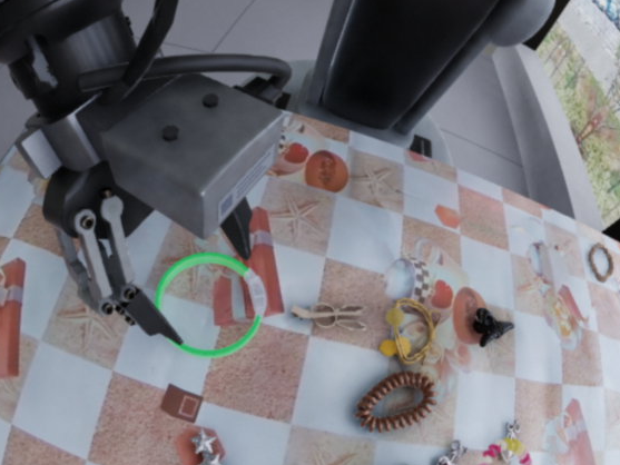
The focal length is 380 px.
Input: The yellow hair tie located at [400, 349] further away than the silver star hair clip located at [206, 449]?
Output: yes
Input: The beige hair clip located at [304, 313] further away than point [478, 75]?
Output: no
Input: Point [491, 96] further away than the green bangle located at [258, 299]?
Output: yes
